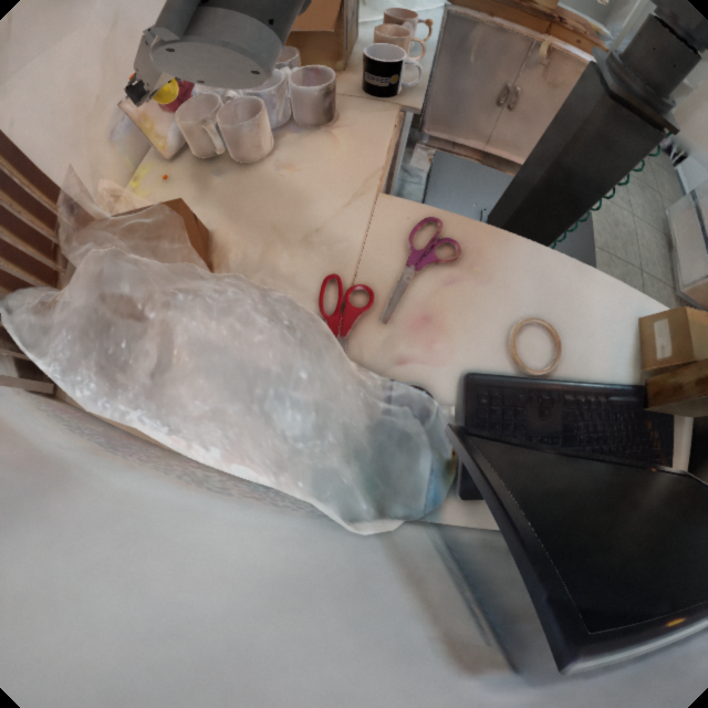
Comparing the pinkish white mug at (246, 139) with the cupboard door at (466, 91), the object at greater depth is the cupboard door.
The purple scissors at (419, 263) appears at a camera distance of 45.1 centimeters.
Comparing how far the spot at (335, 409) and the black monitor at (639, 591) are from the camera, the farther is the spot at (335, 409).
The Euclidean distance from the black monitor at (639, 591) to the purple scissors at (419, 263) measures 43.8 centimeters.
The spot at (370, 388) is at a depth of 39.8 centimeters.
